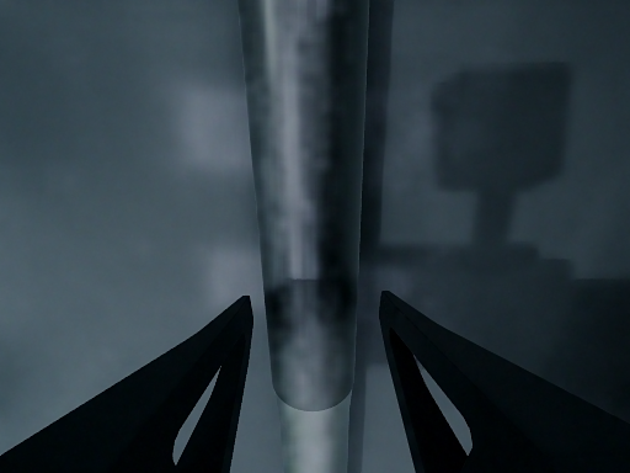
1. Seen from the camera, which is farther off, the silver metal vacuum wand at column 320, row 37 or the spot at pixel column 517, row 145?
That would be the spot at pixel column 517, row 145.
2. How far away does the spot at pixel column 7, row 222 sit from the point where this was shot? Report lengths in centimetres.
Roughly 14.2 centimetres.
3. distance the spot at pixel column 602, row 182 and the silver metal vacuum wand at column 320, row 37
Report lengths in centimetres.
Close to 12.7 centimetres.
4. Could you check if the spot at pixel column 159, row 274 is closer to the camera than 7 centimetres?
nope
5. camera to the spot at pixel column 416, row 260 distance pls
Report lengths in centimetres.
Roughly 12.9 centimetres from the viewpoint.
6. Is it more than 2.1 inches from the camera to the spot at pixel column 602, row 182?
yep
